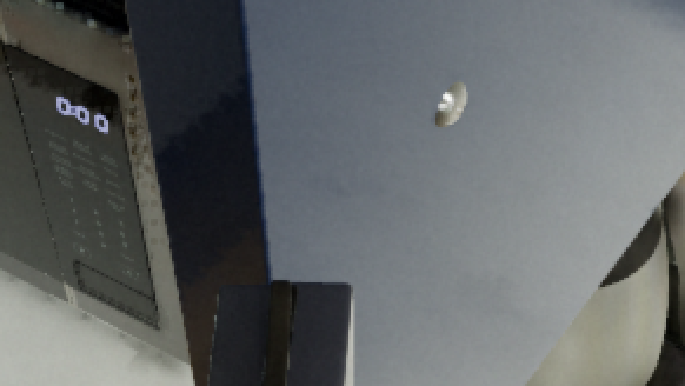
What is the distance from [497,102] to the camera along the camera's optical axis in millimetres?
290

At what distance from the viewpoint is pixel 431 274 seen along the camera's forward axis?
30.4cm

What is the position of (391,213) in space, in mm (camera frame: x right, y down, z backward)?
(8, 3, -271)

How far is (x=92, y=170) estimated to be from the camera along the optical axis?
0.932m

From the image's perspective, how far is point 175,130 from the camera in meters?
0.227

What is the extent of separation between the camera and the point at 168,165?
235mm

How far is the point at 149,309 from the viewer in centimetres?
102.5

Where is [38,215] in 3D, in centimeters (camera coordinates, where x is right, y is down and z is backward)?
(-19.0, 1.4, -101.1)

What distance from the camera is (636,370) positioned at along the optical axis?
101.5cm

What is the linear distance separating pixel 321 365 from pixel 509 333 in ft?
0.771

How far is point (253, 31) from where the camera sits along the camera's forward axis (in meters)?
0.201

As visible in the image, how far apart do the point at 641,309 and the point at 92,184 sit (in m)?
0.338

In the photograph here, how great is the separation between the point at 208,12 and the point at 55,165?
2.517 feet

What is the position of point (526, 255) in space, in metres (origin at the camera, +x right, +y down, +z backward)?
(0.040, 0.014, -0.353)

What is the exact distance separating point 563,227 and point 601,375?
2.114 feet

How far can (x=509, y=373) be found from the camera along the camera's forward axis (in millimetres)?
390
